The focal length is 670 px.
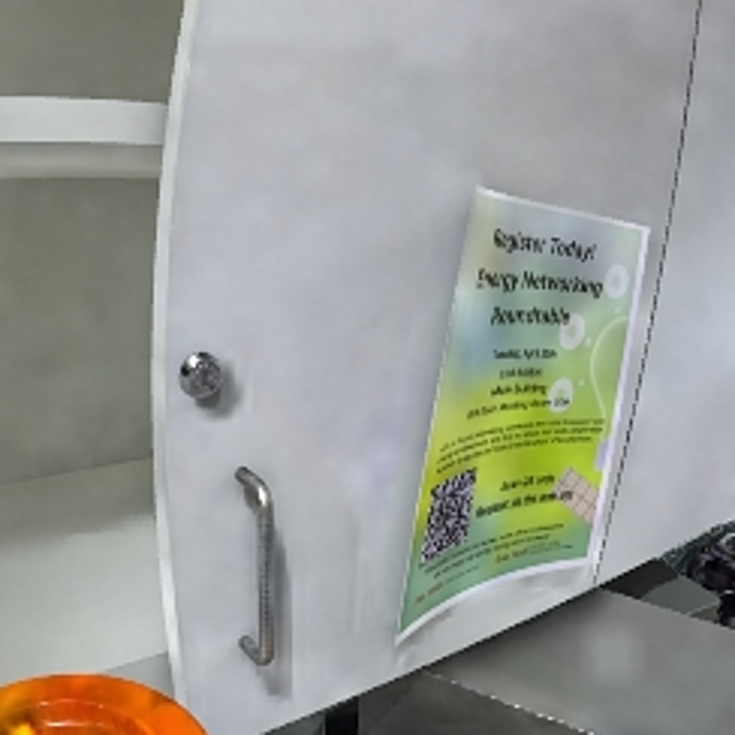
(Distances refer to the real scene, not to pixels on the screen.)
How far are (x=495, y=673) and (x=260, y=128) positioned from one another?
1.337ft

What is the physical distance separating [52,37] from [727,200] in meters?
0.62

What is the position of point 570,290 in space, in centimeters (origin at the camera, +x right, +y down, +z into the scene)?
(13.8, -5.6, 44.6)

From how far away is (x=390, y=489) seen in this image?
0.39 meters

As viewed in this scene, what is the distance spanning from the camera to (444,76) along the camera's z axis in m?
0.34

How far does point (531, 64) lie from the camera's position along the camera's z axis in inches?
14.86

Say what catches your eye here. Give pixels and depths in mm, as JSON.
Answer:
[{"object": "cabinet door", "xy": [519, 170], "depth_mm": 394}]

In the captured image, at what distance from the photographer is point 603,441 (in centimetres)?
49.4

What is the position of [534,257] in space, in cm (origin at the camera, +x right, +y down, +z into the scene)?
(10.5, -7.2, 41.7)

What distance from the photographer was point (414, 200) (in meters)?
0.35

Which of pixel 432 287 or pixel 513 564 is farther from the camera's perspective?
pixel 513 564

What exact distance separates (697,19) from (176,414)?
19.96 inches

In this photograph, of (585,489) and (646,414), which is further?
(646,414)

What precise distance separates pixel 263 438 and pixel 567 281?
237 mm

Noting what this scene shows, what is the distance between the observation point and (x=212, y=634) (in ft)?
1.10

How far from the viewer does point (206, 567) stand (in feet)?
1.07

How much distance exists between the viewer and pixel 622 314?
1.559 ft

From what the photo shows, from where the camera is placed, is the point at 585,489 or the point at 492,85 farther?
the point at 585,489
